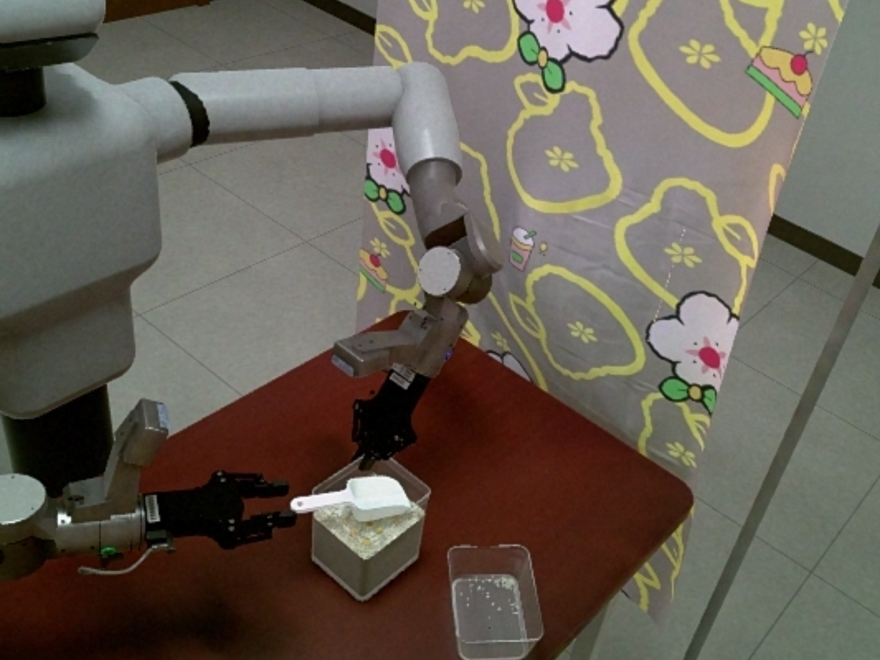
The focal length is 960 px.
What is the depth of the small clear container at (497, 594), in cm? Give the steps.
Physical size ≈ 14.2 cm
Edge pixels: (490, 546), (501, 659)
Size in pixels = √((501 - 490)² + (659 - 546)²) = 114 px
Distance from the camera = focal length · physical size / size in pixels = 960 · 14.2 / 114 = 119.6 cm
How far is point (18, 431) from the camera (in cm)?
121.1
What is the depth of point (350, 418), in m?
1.426
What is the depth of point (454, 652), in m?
1.144
